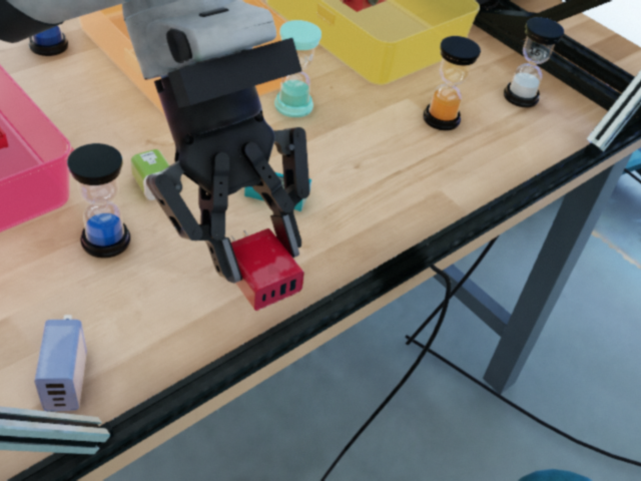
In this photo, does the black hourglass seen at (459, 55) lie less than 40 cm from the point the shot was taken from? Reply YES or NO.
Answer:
NO
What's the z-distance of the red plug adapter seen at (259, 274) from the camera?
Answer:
62.6 cm
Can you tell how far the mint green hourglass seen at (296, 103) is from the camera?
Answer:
89.7 cm
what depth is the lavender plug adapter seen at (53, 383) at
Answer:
58.4 cm
